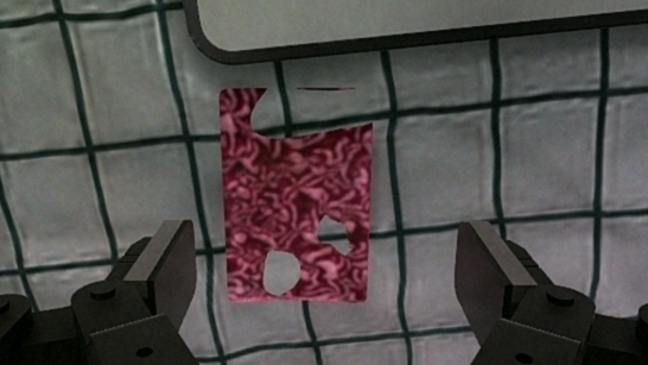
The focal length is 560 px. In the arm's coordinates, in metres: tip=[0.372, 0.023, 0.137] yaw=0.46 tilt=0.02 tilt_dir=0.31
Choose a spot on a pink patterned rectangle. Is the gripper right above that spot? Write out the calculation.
Pink patterned rectangle: pixel (294, 188)
Spot straight below the gripper: (319, 181)
Error right in the image ~ -0.009 m
Error up in the image ~ -0.003 m
Image right, in the arm's axes = (cos(yaw), sin(yaw)) = (cos(0.46), sin(0.46)) = (0.896, 0.444)
Image up, in the arm's axes = (-sin(yaw), cos(yaw)) = (-0.444, 0.896)
Move = error right * image right + error up * image up = -0.009 * (0.896, 0.444) + (-0.003) * (-0.444, 0.896) = (-0.007, -0.007) m
Goal = tip + move = (0.372, 0.023) + (-0.007, -0.007) = (0.365, 0.016) m
Length of the move = sqrt((-0.007)**2 + (-0.007)**2) = 0.010 m
Lined up (within 0.02 m)? 0.010 < 0.02, so yes
